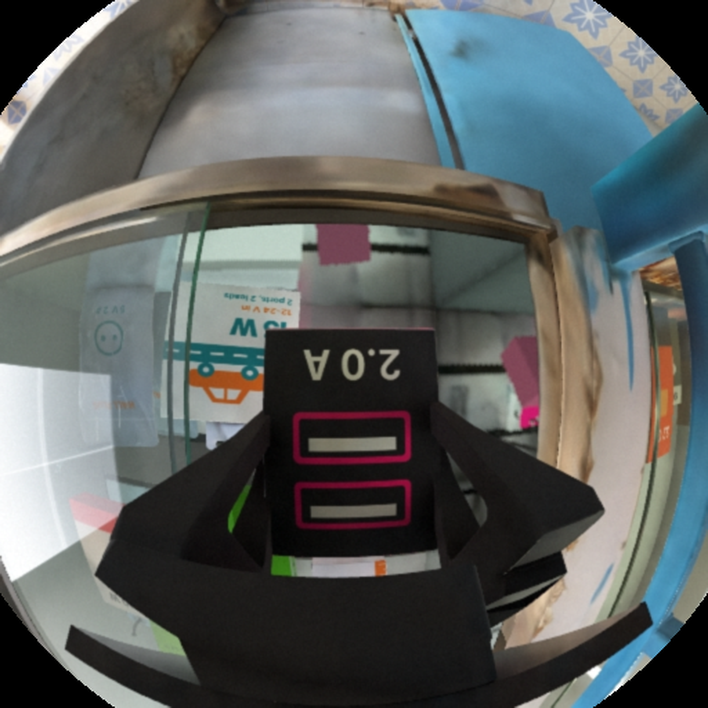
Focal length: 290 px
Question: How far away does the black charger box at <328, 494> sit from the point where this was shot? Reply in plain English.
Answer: The black charger box at <328, 494> sits about 9.3 centimeters away.

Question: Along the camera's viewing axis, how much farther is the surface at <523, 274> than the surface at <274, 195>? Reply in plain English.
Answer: Just about 4.6 centimeters.

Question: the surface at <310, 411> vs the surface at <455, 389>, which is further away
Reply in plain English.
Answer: Probably the surface at <455, 389>.

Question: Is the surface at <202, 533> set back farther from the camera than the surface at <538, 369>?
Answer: No

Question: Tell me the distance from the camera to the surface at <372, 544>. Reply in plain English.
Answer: Approximately 9.0 centimeters.

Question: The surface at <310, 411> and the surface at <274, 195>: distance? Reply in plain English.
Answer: I get 12.6 centimeters.

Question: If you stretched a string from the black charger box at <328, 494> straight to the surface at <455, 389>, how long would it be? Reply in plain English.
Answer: Just about 27.3 centimeters.

